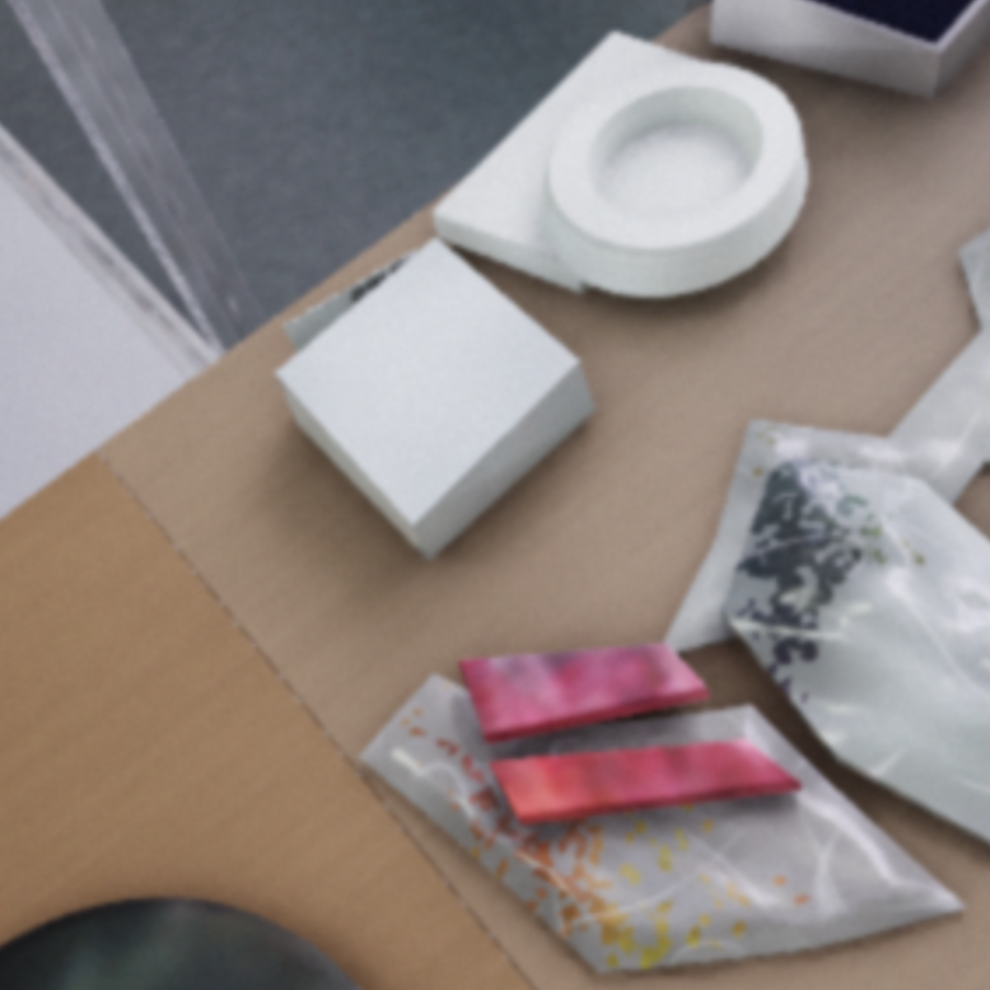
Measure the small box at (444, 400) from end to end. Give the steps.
True size ~ 10.5 cm
Opposite edges: (343, 293), (520, 479)
Apparent size = sqrt((520 - 343)**2 + (479 - 293)**2) = 257 px
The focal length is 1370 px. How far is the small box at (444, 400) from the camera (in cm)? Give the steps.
Depth = focal length * true size / apparent size = 1370 * 10.5 / 257 = 56.0 cm
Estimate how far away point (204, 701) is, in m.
0.51
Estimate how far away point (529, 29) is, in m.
1.79
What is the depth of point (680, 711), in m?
0.47
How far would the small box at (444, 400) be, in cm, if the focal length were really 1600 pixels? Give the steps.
Depth = focal length * true size / apparent size = 1600 * 10.5 / 257 = 65.4 cm
